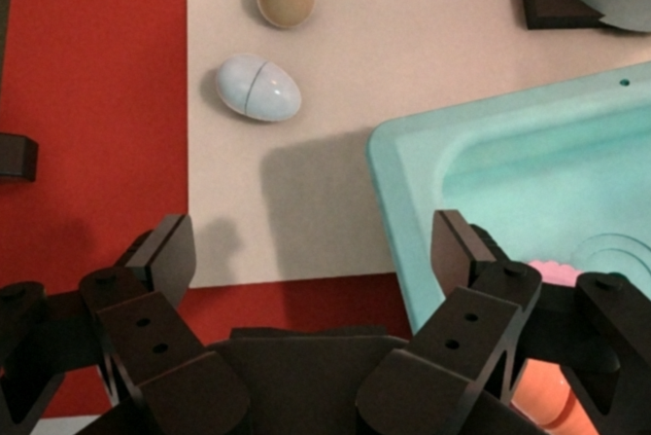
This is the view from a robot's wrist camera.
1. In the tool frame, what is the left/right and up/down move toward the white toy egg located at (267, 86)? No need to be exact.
Left by 3 centimeters, then up by 3 centimeters
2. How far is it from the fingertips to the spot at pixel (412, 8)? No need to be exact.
26 centimeters
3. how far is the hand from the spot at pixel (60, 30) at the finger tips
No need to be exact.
31 centimeters
